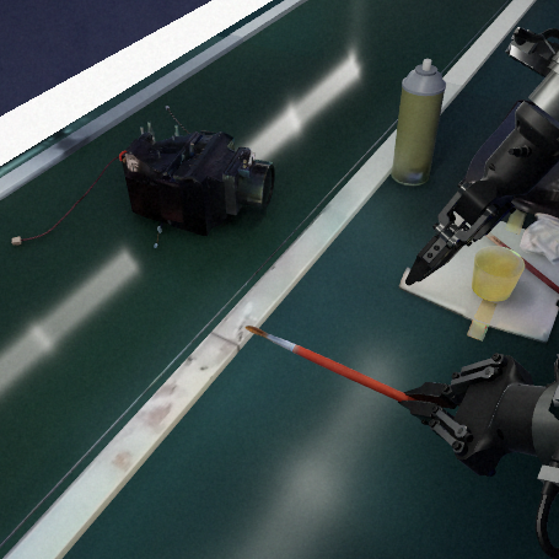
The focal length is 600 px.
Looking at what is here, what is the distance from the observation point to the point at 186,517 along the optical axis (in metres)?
0.587

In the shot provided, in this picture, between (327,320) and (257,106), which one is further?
(257,106)

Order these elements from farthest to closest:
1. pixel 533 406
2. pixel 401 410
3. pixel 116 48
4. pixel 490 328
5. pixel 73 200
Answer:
pixel 73 200
pixel 490 328
pixel 401 410
pixel 533 406
pixel 116 48

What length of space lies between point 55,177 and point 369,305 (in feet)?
1.968

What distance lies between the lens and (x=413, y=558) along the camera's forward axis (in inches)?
21.81

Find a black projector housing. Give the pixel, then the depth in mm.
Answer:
(210, 184), 858 mm

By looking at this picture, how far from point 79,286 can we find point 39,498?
0.313 m

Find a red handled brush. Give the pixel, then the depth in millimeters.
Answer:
(377, 385), 561 millimeters

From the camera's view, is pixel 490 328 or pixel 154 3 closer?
pixel 154 3

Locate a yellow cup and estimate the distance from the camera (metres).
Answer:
(493,281), 0.755 metres

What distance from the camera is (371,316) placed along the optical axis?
775mm

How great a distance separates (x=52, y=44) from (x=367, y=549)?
501 millimetres

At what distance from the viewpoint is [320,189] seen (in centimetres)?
98.2

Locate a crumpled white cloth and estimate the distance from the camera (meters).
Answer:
[546, 241], 0.846 meters

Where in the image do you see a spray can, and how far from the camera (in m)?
(413, 102), 0.884 m

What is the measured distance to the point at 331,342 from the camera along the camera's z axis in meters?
0.745

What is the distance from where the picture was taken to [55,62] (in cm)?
27.2

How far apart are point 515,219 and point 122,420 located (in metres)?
0.635

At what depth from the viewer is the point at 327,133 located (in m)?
1.111

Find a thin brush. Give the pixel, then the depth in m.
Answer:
(543, 277), 0.804 m

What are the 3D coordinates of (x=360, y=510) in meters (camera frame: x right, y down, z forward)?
(0.080, 0.229, 0.588)

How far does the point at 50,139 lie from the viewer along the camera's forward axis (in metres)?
1.122

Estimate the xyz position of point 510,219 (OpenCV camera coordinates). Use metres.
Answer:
(0.348, -0.091, 0.905)
